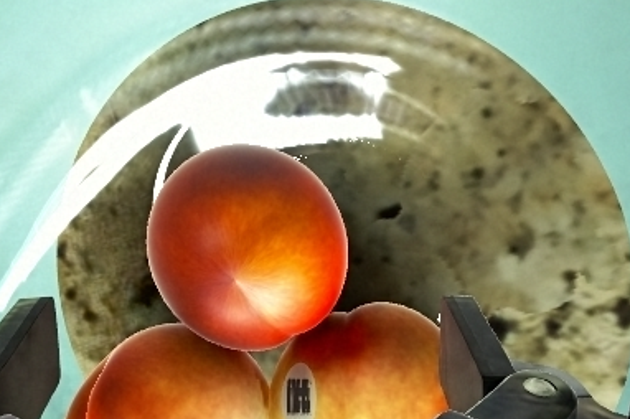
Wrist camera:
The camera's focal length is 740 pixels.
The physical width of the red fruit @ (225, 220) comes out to 6.2 cm.
